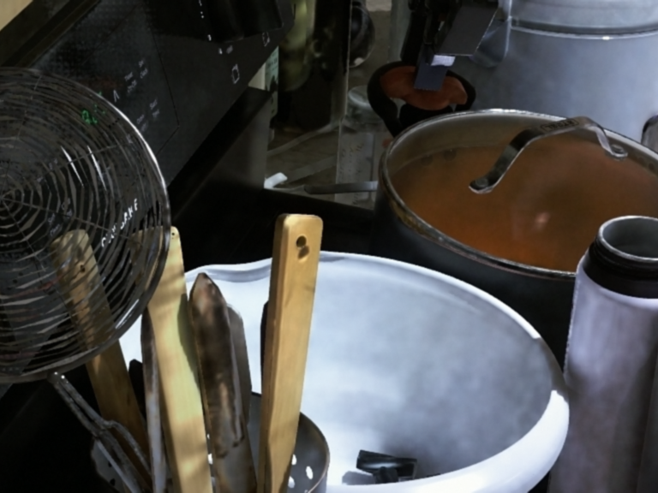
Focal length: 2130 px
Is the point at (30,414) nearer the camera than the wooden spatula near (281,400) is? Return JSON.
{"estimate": false}
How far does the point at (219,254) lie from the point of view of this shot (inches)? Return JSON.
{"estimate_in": 64.6}
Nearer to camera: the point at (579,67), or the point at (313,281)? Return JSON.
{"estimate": "point at (313,281)"}
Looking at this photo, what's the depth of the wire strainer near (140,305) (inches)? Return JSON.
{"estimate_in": 41.3}
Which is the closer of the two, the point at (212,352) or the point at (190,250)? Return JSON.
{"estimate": "point at (212,352)"}
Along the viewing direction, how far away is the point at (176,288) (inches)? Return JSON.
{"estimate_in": 42.2}
